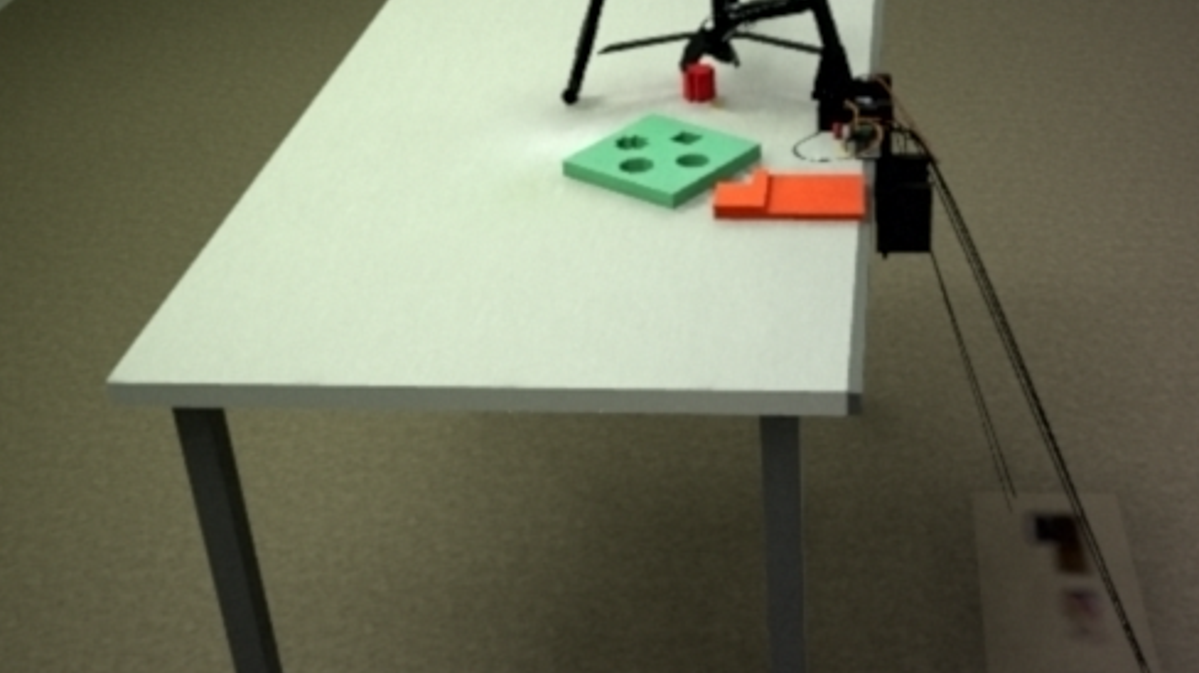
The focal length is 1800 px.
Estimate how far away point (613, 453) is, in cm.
298.8
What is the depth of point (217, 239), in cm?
206.3
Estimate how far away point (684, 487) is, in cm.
289.7
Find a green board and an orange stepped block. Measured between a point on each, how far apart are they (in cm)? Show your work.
Green board: pixel (679, 175), depth ≈ 212.5 cm
Orange stepped block: pixel (836, 192), depth ≈ 209.7 cm
Gap in the image plane ≈ 18.6 cm
Depth gap = 212.5 - 209.7 = 2.8 cm
Distance = √(gap in the image plane² + depth gap²) = √(18.6² + 2.8²) = 18.8 cm
